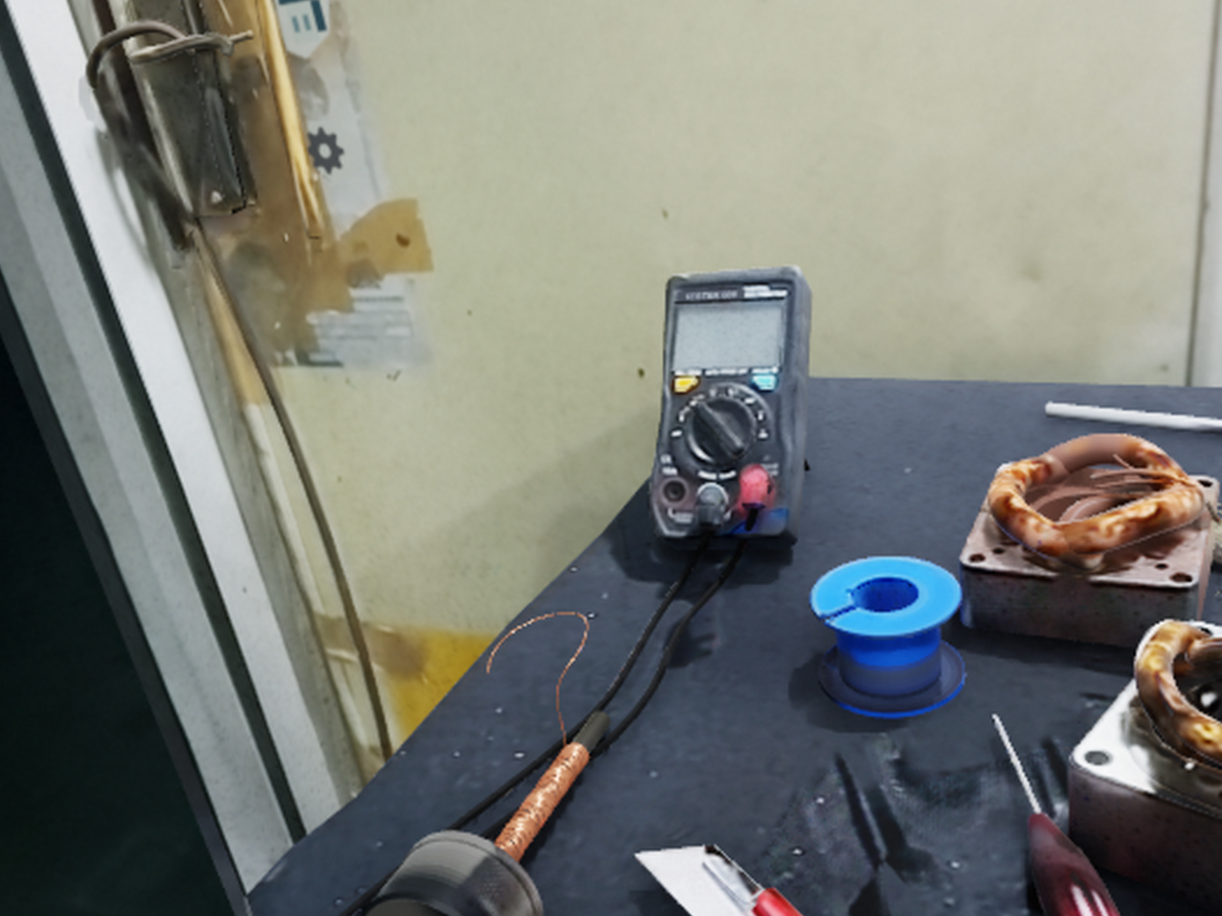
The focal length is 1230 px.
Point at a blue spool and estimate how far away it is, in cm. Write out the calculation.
Pixel: (907, 611)
Edge pixels: (884, 556), (889, 716)
Apparent span = sqrt((889 - 884)^2 + (716 - 556)^2) = 160 px
True span: about 5.8 cm
Distance from the camera = focal length * true span / apparent span = 1230 * 5.8 / 160 = 44.6 cm
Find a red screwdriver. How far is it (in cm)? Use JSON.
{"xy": [1072, 910], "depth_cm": 31.4}
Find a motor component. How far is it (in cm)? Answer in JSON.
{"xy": [453, 880], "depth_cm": 32.6}
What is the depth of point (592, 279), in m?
0.731
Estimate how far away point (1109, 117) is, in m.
0.563
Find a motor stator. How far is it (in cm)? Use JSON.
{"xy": [1028, 553], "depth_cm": 43.2}
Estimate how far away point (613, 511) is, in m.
0.812
